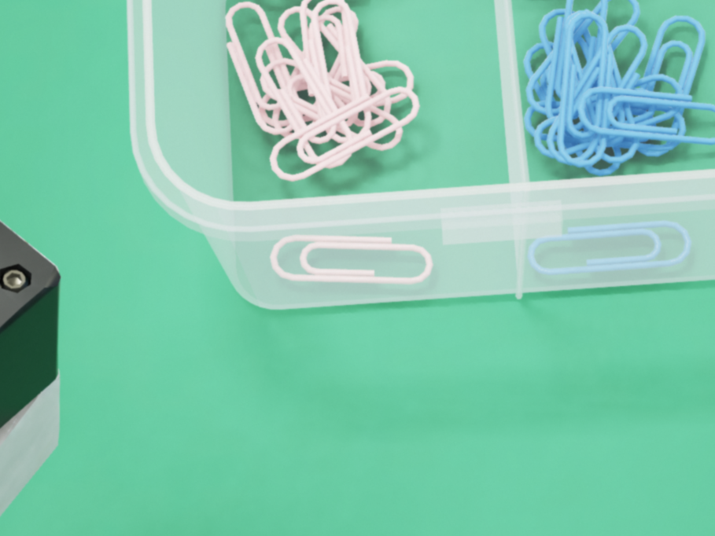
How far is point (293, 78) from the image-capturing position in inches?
17.79

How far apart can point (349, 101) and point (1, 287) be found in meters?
0.147

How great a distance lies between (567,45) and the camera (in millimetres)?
446

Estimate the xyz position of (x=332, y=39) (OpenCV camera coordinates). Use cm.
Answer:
(-0.4, -4.1, 45.5)

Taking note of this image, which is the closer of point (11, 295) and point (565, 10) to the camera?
point (11, 295)

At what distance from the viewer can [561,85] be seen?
0.448 metres

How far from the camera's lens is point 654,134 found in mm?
444

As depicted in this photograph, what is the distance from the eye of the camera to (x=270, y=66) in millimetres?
453

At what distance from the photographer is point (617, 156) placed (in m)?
0.447

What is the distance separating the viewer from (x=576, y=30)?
1.483ft

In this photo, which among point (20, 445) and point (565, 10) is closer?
point (20, 445)

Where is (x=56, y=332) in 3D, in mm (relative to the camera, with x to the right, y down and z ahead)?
(-38, 8, 324)

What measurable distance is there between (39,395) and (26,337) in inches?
0.71

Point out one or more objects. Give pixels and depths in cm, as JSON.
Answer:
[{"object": "pink paper clips", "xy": [322, 82], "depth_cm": 45.0}, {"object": "blue paper clips", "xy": [595, 91], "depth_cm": 44.2}]

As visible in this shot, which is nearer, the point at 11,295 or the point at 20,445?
the point at 11,295

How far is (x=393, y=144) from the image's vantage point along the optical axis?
17.56 inches

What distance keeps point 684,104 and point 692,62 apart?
0.011 meters
